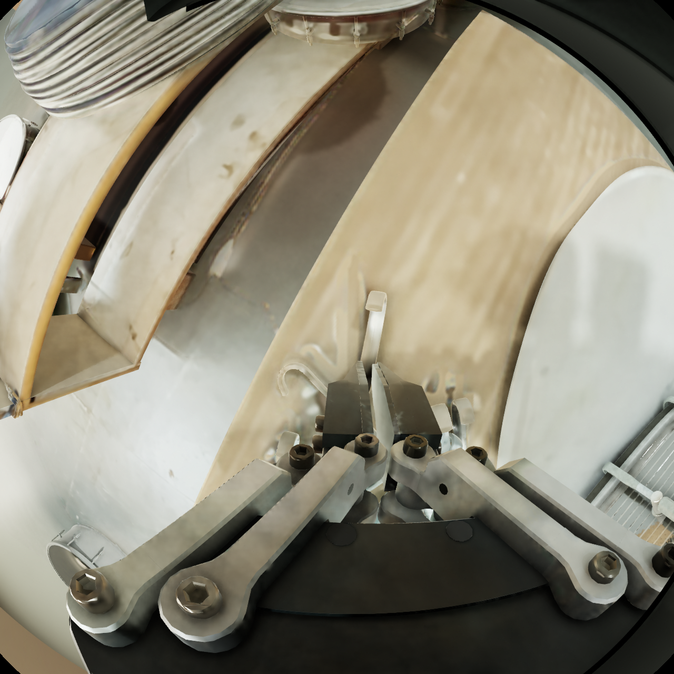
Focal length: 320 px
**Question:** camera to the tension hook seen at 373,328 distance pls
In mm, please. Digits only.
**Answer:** 134

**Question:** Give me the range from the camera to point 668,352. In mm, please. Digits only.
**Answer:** 134

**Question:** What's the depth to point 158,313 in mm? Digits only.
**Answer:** 461

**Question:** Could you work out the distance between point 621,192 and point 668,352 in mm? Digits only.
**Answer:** 115

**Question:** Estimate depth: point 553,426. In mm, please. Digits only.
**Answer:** 138

